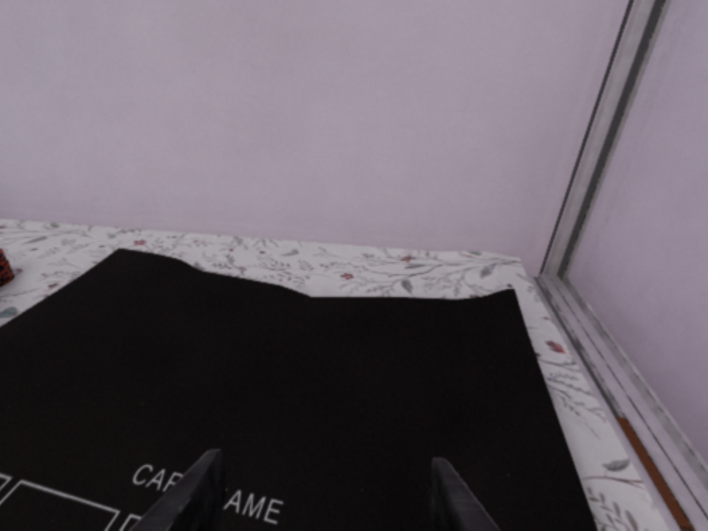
tool tip to the surface at (319,420) (cm): 18.0
tool tip to the surface at (113,334) (cm): 31.7
tool tip to the surface at (630,460) (cm): 26.9
